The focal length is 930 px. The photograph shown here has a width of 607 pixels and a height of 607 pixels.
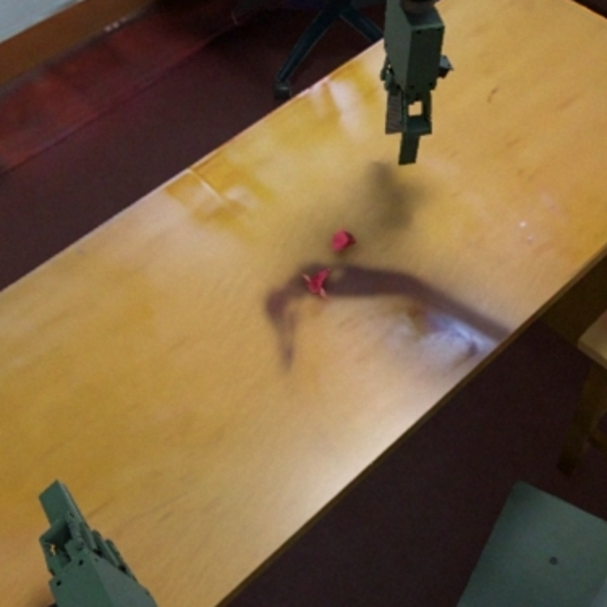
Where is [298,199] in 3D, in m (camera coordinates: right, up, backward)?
(-0.007, 0.143, -1.274)

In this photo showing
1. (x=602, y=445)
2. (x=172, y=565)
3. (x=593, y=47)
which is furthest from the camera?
(x=602, y=445)

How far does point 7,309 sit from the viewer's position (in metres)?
1.21

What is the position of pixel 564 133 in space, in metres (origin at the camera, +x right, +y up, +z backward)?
(0.376, 0.245, -1.311)

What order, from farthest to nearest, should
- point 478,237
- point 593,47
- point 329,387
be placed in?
point 593,47 → point 478,237 → point 329,387

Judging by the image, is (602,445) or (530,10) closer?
(530,10)

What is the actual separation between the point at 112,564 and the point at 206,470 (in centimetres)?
23.4

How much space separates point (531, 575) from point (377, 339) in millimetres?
519

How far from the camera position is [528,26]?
1445 mm

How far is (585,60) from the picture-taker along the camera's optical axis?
1393 mm

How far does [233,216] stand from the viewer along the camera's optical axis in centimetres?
126.6

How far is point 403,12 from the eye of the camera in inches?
40.40

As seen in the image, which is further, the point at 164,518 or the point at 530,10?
the point at 530,10

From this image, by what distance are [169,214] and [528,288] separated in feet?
1.62

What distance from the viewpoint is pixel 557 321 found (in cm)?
197.0

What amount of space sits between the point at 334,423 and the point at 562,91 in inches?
25.18

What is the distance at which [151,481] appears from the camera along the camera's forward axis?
105.9cm

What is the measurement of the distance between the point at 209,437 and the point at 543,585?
623 millimetres

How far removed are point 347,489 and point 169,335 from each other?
0.30m

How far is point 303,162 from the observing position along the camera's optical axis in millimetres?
1313

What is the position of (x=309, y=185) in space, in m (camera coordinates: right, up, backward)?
(0.009, 0.165, -1.288)

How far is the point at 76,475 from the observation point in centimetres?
107.0

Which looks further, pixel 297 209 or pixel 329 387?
pixel 297 209
